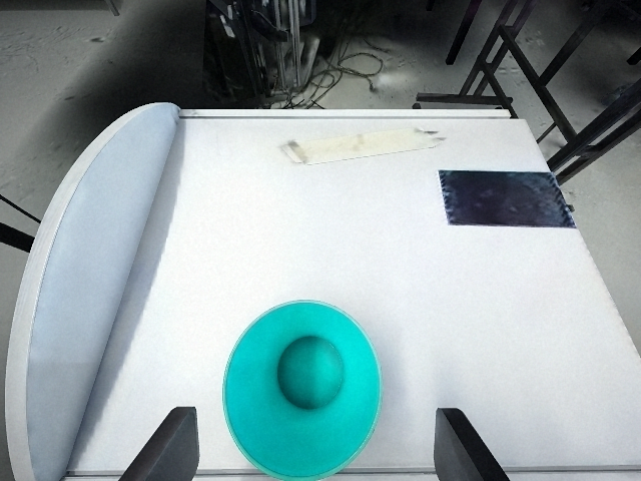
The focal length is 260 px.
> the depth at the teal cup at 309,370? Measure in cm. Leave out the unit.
13.7
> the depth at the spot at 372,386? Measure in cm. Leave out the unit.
8.4
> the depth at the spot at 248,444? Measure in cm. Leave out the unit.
7.4
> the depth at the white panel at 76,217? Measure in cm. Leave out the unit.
12.7
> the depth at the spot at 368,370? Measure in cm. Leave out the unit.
8.9
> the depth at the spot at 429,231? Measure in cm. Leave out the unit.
17.6
